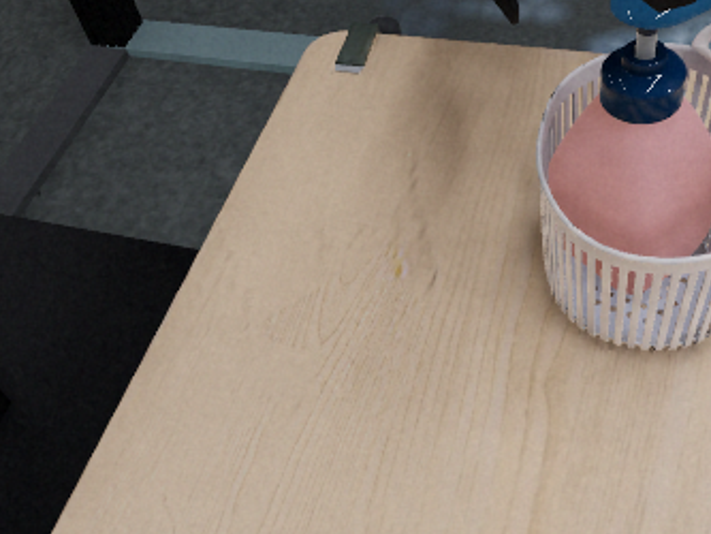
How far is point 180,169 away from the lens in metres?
1.494

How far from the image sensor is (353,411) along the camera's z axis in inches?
19.23

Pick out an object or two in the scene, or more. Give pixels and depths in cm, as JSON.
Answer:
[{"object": "white basket", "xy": [701, 274], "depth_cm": 50.0}]

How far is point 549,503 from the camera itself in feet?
1.453

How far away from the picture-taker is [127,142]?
1.555 metres

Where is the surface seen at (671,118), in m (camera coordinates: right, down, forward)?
(0.144, -0.068, 0.423)

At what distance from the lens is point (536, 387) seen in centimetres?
47.9

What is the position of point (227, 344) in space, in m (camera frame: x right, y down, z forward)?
(-0.073, 0.044, 0.526)

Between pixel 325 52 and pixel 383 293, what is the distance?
22.2cm

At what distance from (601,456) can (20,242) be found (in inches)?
33.61

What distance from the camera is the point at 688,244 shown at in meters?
0.478

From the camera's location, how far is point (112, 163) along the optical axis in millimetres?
1530

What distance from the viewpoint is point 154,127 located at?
5.139 ft

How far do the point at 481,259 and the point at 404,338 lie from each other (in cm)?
6.7

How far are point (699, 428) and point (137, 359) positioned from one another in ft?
2.177
